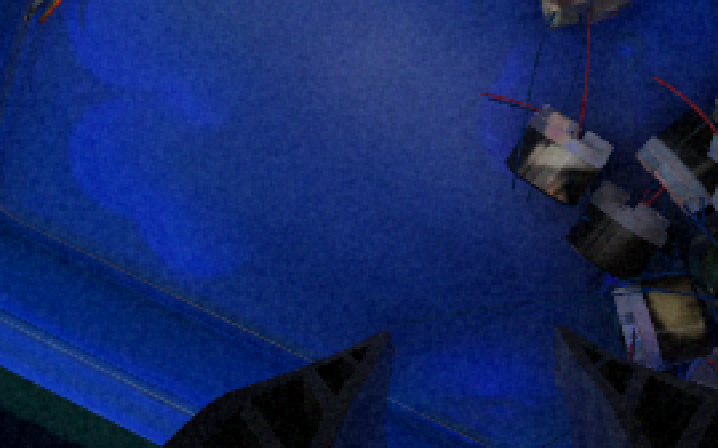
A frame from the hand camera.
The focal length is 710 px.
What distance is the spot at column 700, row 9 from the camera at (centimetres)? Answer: 16 centimetres
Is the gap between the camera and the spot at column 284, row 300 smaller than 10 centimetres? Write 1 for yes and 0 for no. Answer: 0
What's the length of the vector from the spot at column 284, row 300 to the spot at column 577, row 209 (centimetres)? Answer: 8 centimetres
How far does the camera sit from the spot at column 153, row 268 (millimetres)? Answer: 204 millimetres
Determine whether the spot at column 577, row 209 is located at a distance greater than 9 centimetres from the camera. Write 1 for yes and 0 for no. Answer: 1
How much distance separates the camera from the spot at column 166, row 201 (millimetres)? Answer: 200 millimetres
